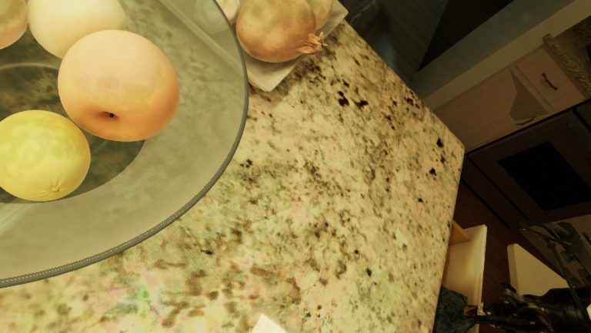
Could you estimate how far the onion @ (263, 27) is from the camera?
It's about 0.345 m away.
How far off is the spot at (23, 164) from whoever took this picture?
Maybe 0.190 m.
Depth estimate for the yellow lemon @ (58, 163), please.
Maybe 0.200 m.
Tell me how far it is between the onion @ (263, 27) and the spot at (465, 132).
That's roughly 2.074 m.
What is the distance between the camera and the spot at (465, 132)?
Estimated at 2.069 m.
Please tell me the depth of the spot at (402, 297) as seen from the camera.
It's about 0.398 m away.
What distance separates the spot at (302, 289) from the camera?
That's 0.331 m.
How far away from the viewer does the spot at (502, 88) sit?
The camera is 1.791 m from the spot at (502, 88).
